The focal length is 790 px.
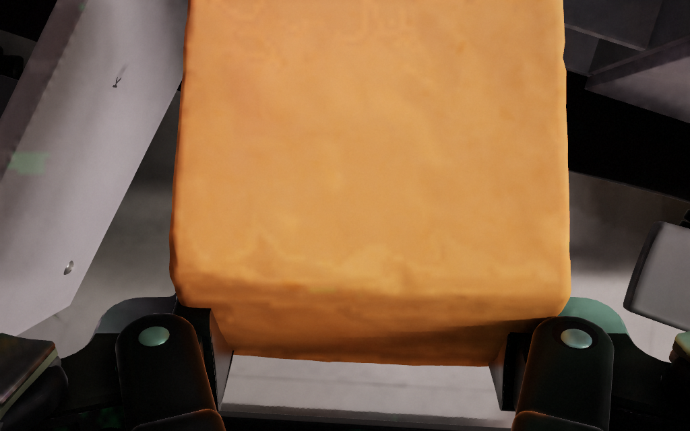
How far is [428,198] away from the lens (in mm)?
118

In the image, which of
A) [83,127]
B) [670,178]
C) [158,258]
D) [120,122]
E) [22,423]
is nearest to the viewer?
[22,423]

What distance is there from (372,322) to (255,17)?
5.1 cm

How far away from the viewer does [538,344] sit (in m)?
0.12

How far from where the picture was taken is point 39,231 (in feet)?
1.12

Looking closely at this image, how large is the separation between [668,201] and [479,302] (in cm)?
104.5

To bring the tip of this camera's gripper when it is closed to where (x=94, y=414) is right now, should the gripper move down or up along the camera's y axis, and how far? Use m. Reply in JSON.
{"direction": "down", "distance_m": 0.023}

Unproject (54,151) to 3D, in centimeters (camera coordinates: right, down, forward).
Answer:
(-11.4, -2.5, 31.0)

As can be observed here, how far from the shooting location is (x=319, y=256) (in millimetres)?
118

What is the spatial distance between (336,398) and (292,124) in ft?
3.28

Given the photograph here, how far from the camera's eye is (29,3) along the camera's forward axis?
600 mm

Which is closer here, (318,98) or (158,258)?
(318,98)

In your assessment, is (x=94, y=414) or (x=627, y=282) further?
(x=627, y=282)

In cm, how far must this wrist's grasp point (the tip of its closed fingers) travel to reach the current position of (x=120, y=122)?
24.4

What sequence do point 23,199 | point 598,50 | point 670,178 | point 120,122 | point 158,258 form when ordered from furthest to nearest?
point 158,258 > point 670,178 > point 598,50 > point 120,122 > point 23,199

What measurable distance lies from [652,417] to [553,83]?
5.0 centimetres

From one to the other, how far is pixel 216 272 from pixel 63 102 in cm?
20.2

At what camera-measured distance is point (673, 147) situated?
60.8cm

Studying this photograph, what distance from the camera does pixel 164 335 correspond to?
0.381 ft

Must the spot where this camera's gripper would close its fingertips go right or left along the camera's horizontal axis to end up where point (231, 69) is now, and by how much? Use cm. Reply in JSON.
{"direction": "left", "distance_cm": 2.0}

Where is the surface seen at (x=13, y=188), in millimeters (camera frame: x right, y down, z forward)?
(-121, -10, 289)

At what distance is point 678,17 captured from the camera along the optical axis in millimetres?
406

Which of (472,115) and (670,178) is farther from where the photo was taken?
(670,178)

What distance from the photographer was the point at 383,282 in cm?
11.8

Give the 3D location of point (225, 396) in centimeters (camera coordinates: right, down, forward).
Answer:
(-16.3, 24.7, 107.9)

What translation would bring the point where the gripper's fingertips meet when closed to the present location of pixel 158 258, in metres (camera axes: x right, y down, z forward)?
(-0.255, 0.053, 0.900)

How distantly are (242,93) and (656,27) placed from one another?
14.86 inches
